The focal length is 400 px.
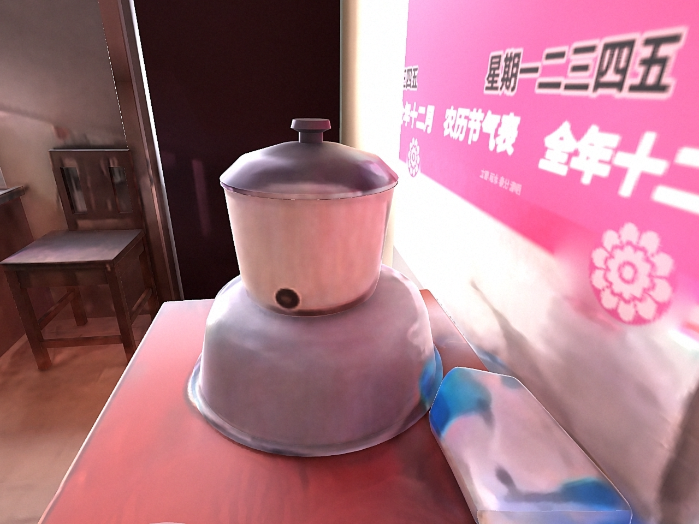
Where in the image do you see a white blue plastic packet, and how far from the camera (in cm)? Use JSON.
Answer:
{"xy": [490, 434], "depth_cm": 34.4}

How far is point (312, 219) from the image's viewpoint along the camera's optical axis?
13.92 inches

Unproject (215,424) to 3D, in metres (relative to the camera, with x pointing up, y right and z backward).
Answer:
(-0.164, -0.134, -0.403)

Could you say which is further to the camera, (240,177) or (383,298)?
(383,298)

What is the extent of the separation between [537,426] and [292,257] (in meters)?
0.257

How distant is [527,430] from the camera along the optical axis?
1.105ft

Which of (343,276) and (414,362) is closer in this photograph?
(343,276)

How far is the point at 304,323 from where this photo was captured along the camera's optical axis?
40.1cm

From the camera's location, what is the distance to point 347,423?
38.0 cm

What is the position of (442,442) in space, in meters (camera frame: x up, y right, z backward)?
(-0.165, 0.085, -0.365)

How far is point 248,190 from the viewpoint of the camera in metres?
0.351

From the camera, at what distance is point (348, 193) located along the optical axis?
0.350m

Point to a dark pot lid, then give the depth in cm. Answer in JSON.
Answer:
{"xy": [350, 166], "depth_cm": 36.6}

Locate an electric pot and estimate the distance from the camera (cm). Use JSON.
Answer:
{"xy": [283, 275], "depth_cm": 38.0}

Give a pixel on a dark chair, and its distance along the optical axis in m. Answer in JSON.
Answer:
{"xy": [54, 257], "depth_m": 1.525}

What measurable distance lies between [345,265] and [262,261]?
0.080m

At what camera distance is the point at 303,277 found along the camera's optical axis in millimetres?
380

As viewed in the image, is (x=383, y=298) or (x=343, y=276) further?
(x=383, y=298)

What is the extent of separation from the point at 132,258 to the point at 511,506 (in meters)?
1.799

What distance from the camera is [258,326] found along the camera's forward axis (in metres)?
0.398

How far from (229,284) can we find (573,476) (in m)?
0.389
